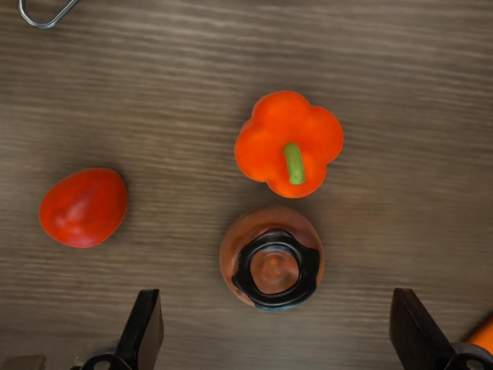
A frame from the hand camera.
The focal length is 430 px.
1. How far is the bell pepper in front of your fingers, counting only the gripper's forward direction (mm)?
35 millimetres
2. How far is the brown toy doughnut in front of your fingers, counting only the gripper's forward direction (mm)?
68 millimetres
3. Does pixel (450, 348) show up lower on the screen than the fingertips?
Yes
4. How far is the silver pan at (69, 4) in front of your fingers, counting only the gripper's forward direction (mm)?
69 millimetres
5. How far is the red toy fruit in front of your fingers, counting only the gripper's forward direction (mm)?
60 millimetres
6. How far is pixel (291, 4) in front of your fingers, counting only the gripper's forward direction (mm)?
93 millimetres
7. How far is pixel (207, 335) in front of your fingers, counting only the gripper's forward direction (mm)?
90 millimetres
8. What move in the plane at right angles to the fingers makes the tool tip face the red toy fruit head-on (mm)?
Left by 89 millimetres, up by 12 millimetres
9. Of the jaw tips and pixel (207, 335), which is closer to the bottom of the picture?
Pixel (207, 335)
